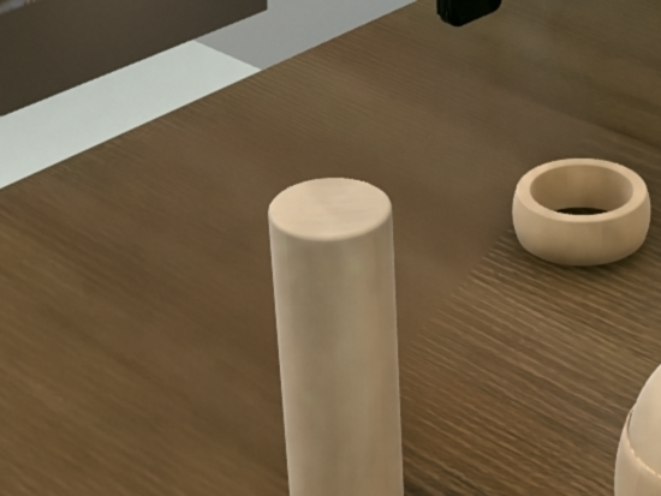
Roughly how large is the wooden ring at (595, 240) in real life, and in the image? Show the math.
Physical size ≈ 4.2 cm
Edge pixels: (511, 211), (650, 211)
Size in pixels = 650 − 511 = 139 px
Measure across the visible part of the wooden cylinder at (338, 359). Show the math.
Physical size ≈ 2.9 cm
Edge pixels: (280, 363), (397, 355)
Size in pixels = √((397 − 280)² + (363 − 355)²) = 117 px
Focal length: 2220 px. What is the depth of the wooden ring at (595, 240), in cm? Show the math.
Depth = focal length × physical size ÷ size in pixels = 2220 × 4.2 ÷ 139 = 67.1 cm
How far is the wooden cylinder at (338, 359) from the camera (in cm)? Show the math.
Depth = focal length × physical size ÷ size in pixels = 2220 × 2.9 ÷ 117 = 55.0 cm
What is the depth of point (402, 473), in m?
0.571
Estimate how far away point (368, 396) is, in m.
0.544
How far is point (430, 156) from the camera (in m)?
0.736
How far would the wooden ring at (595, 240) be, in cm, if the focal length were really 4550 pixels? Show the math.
Depth = focal length × physical size ÷ size in pixels = 4550 × 4.2 ÷ 139 = 137.5 cm
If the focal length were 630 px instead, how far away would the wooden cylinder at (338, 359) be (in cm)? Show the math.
Depth = focal length × physical size ÷ size in pixels = 630 × 2.9 ÷ 117 = 15.6 cm
